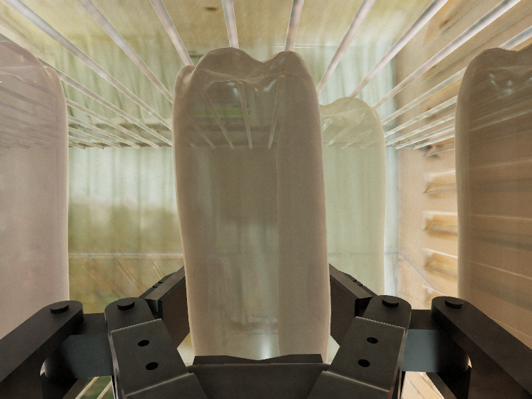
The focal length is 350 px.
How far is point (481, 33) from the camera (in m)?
0.319
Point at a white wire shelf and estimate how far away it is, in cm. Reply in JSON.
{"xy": [64, 76], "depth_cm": 16.9}
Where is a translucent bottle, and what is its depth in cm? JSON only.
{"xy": [261, 143], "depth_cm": 9.8}
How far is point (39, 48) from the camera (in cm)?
45.3
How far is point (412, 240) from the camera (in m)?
0.433
